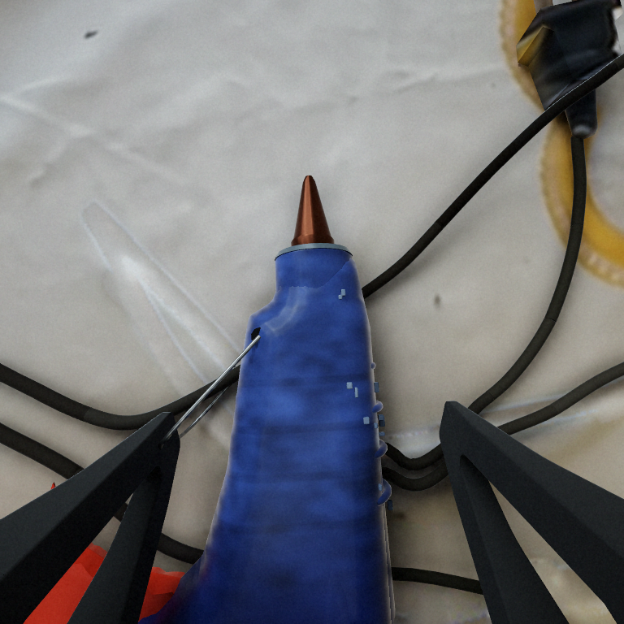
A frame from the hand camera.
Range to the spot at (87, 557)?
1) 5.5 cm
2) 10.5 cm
2
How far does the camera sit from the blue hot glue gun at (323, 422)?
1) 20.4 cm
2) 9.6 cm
2
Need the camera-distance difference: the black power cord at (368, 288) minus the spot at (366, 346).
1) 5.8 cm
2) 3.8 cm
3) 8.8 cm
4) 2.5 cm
4
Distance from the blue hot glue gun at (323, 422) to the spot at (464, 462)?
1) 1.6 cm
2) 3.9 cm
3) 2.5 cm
2
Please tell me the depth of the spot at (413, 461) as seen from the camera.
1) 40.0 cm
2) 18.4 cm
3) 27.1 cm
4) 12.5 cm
4
